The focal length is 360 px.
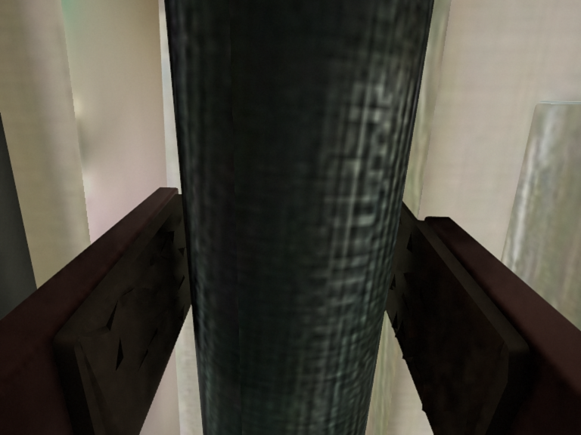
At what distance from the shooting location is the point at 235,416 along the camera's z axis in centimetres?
6.0

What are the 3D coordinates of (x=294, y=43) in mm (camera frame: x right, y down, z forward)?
(0, -18, 38)

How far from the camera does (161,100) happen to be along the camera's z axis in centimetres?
8.9

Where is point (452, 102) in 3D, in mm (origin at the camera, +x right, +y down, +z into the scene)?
(24, -17, 52)

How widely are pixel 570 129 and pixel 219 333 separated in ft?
0.264

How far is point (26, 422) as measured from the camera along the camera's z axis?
29 mm

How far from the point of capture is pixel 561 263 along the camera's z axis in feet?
0.250

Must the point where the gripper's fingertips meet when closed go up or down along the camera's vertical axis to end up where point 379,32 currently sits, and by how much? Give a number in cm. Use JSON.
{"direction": "up", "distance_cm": 2.6}

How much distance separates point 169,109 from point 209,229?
0.177 feet

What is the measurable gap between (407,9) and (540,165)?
2.48 inches

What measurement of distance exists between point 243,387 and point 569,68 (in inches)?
2.66

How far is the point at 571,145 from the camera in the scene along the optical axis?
74 mm

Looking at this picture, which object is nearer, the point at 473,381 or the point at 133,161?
the point at 473,381

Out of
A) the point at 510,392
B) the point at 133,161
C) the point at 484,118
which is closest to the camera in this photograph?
the point at 510,392

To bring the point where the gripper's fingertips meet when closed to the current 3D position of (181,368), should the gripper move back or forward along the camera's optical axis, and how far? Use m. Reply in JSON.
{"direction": "forward", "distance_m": 0.044}

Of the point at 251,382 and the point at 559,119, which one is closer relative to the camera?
the point at 251,382

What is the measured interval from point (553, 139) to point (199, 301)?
0.269ft

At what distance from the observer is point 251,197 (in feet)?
0.147

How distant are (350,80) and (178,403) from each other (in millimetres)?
120

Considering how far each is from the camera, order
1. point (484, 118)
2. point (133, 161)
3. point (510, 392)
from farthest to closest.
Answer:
point (133, 161) > point (484, 118) > point (510, 392)

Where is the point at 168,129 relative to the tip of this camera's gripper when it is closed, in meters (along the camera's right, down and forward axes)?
(-0.031, -0.029, 0.020)

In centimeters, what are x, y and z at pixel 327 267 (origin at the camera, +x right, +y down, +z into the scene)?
(0.5, 0.7, 4.8)

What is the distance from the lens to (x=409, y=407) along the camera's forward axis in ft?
0.230

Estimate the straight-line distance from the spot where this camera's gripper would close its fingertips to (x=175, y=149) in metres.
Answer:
0.044

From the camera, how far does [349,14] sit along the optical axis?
3.8cm

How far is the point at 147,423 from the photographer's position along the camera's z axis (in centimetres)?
9.2

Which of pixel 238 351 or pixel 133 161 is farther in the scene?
pixel 133 161
